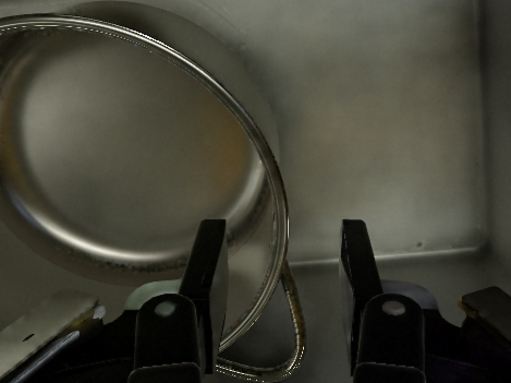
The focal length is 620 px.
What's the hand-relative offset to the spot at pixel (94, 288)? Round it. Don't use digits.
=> Eight centimetres to the left, six centimetres down, six centimetres forward.
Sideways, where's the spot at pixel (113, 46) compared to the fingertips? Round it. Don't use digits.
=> Six centimetres to the left.
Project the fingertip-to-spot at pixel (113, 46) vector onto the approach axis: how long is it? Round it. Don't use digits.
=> Eight centimetres.
